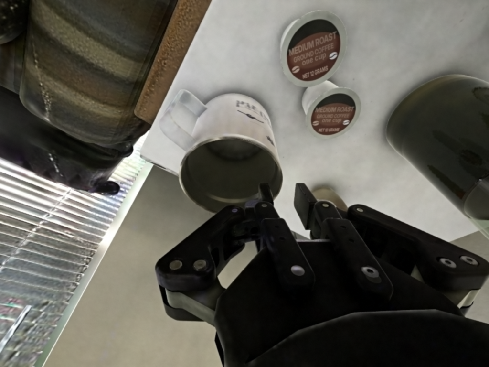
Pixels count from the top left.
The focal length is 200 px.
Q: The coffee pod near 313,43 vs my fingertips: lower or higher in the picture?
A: Higher.
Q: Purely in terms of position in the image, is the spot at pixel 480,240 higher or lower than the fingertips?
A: Lower.
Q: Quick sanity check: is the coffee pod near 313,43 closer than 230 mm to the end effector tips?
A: Yes.
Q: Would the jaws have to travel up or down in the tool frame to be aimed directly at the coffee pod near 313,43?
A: Up.
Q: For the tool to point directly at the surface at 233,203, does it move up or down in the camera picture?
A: Down.
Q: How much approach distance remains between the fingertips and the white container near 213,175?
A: 64 mm.
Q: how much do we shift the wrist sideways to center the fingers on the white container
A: Left 65 mm.
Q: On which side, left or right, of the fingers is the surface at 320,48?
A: Right.
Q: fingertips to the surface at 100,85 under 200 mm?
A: No.
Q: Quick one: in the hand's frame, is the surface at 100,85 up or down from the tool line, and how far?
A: Up 89 mm.
